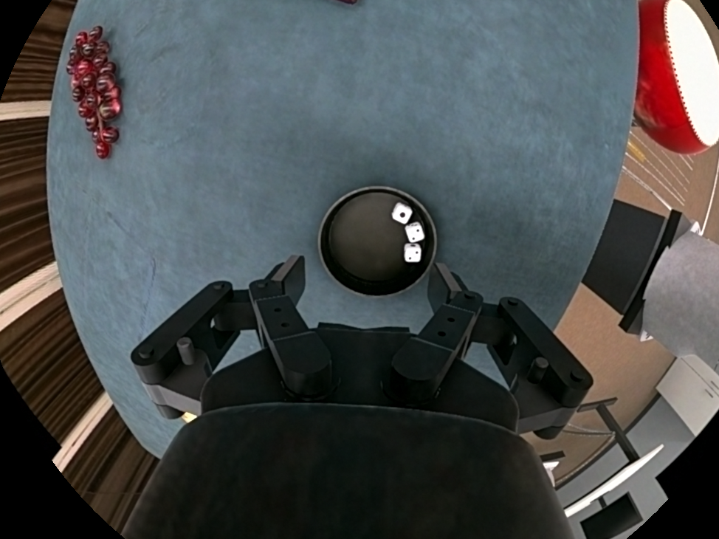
**Question:** Would moving the gripper 12 cm in its pointing direction leave it still before the surface at (440, 132)?
**Answer:** No.

**Question:** Needed: the hand-frame displacement taking the fingertips to the dark red grapes at (112, 108).
**Answer:** Left by 24.3 cm / up by 13.5 cm / forward by 3.6 cm.

**Question:** Which one's closer to the fingers, the surface at (318, 319) or the surface at (159, 7)?
**Answer:** The surface at (318, 319).

**Question:** Determine the left-right offset of the surface at (440, 132) from the fingertips.
**Answer:** Right by 5.1 cm.

